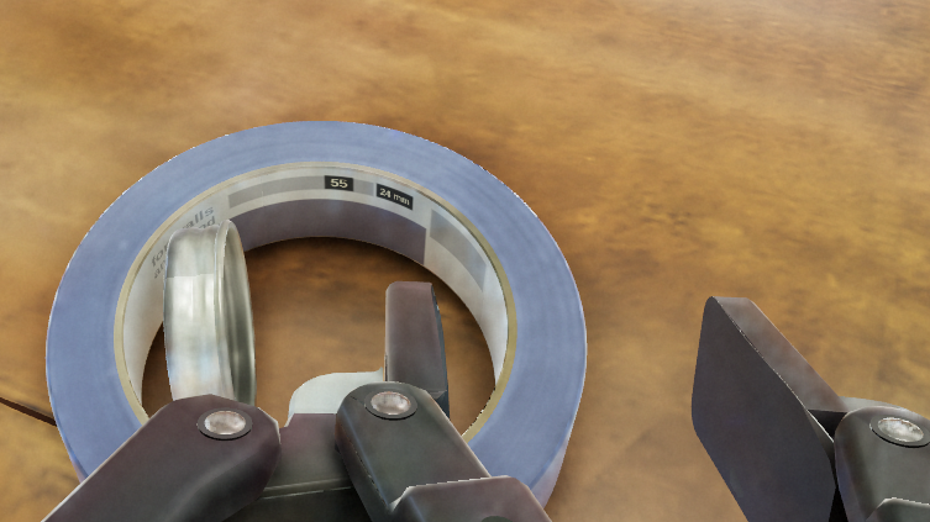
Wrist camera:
Work out how much the end effector should move sideways and vertically to point at the blue tape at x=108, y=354.
1: 80 millimetres left, 22 millimetres up
2: 80 millimetres right, 22 millimetres up
3: 80 millimetres right, 22 millimetres down
4: 80 millimetres left, 22 millimetres down
=> 4
gap between jaw tips and the silver jar lid?
1: 307 millimetres
2: 141 millimetres
3: 65 millimetres
=> 3
Along the gripper's forward direction, how far do the fingertips have left to the blue tape?
1: 38 millimetres
2: 219 millimetres
3: 122 millimetres
4: 68 millimetres
=> 1
In the end effector frame, what up/down move lines me up with the spot at x=710, y=17?
1: 27 millimetres down
2: 27 millimetres up
=> 2
Before grasping the spot at x=710, y=17, should you move the gripper right?
1: No
2: Yes
=> 2
How far is the spot at x=710, y=17 in front of your fingers, counting only the gripper's forward direction?
1: 168 millimetres
2: 327 millimetres
=> 1
